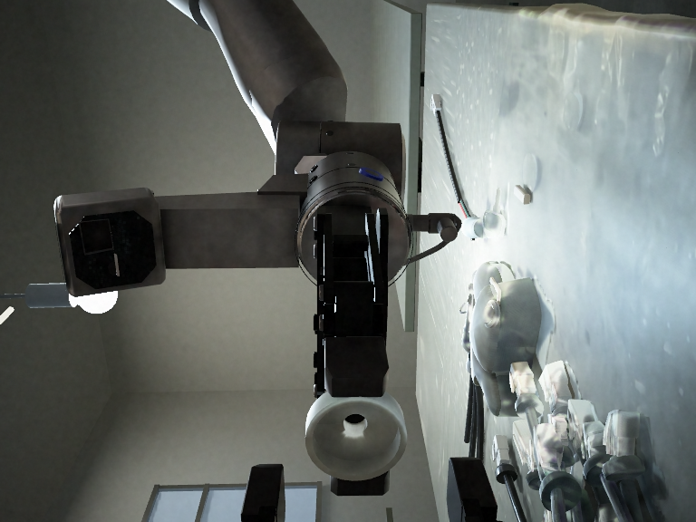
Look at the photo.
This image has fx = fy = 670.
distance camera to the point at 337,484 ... 0.197 metres
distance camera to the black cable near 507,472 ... 0.651 metres
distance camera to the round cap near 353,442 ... 0.199 metres
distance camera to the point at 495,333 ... 0.576 metres
